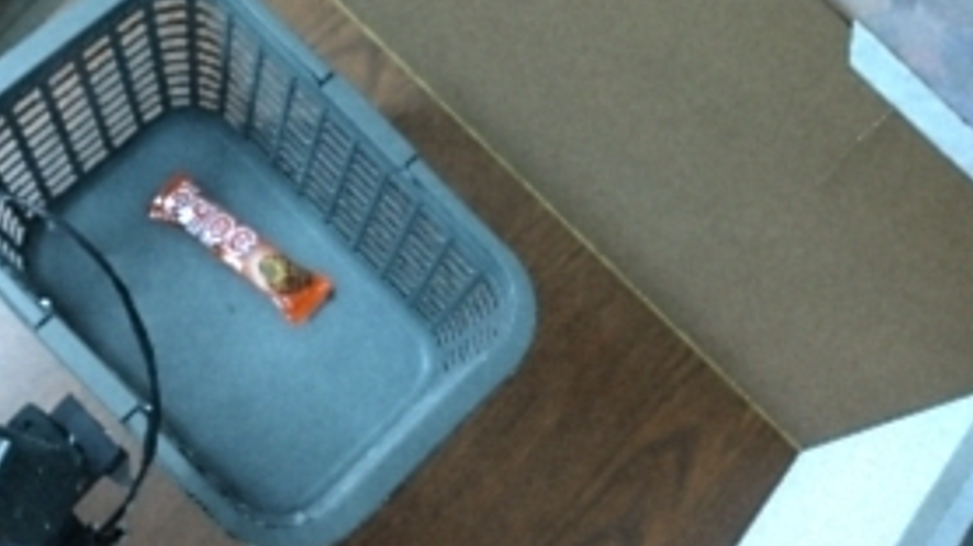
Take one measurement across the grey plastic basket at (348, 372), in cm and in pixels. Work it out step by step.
True span ~ 44.1 cm
Opposite edges: (31, 33), (426, 456)
Span in the image = sqrt((426 - 31)**2 + (456 - 33)**2) = 579 px
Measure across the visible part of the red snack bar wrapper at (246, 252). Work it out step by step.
True span ~ 17.1 cm
Opposite edges: (164, 190), (315, 304)
Span in the image = sqrt((315 - 164)**2 + (304 - 190)**2) = 189 px
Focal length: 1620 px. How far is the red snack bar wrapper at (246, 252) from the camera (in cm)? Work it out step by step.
Distance from the camera = focal length * true span / span in the image = 1620 * 17.1 / 189 = 146.6 cm
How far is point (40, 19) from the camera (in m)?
2.294
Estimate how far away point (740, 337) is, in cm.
145.9
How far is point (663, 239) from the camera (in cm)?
142.7
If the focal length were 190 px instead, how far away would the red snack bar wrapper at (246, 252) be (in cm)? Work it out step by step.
Distance from the camera = focal length * true span / span in the image = 190 * 17.1 / 189 = 17.2 cm
